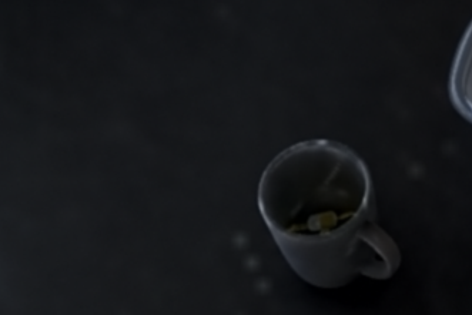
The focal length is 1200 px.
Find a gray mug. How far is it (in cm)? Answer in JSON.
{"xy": [311, 187], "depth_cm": 100.3}
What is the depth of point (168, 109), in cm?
113.0
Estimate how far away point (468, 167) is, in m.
1.053
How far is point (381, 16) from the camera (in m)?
1.158
